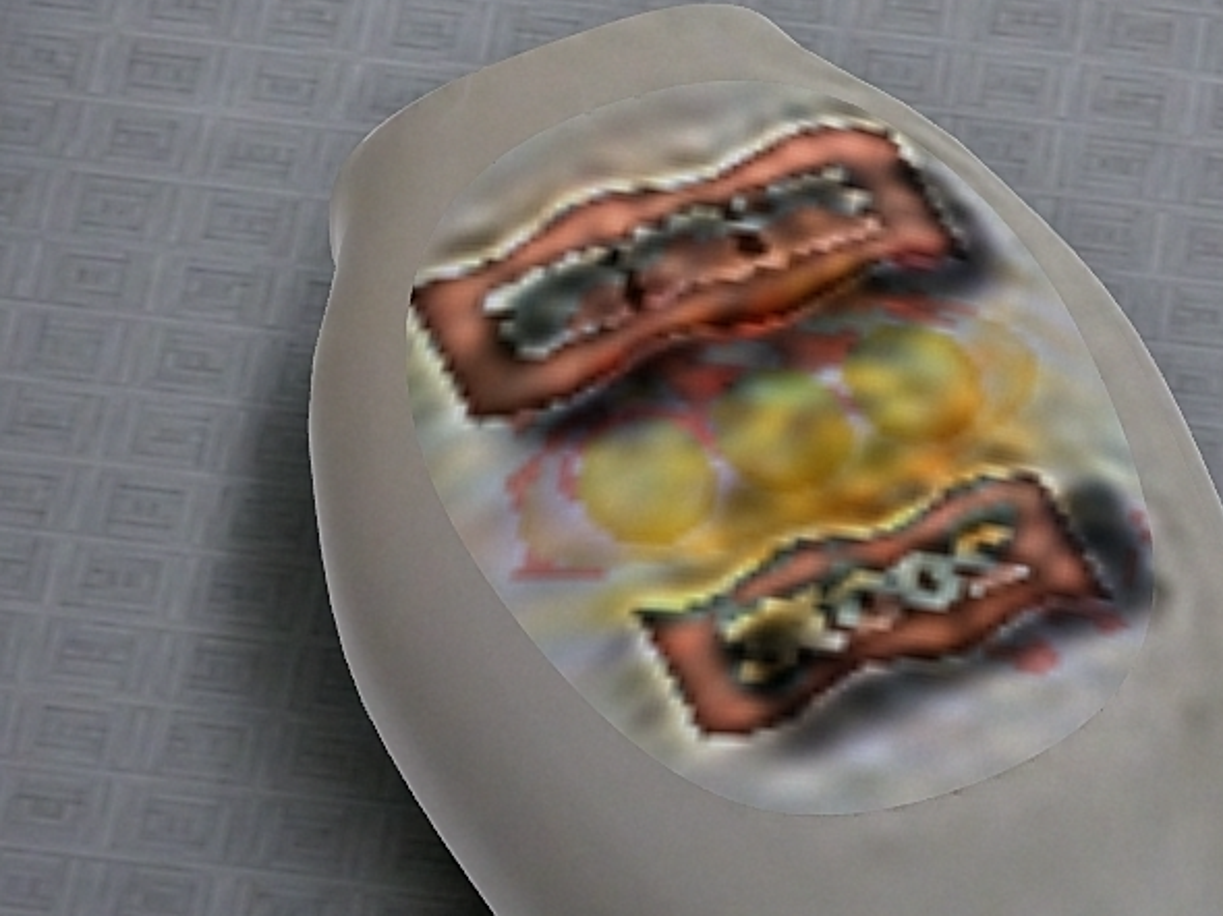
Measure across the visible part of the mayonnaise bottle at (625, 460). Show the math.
Actual size ≈ 7.7 cm
Opposite edges: (310, 460), (1204, 460)
Size in the image = 1204 - 310 = 894 px
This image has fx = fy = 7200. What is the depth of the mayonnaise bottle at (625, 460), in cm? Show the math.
Depth = focal length * actual size / size in the image = 7200 * 7.7 / 894 = 62.0 cm
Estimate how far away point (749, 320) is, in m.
0.619
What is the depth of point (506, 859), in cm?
60.3
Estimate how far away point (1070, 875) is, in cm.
58.8
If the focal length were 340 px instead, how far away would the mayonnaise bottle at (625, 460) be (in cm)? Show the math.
Depth = focal length * actual size / size in the image = 340 * 7.7 / 894 = 2.9 cm
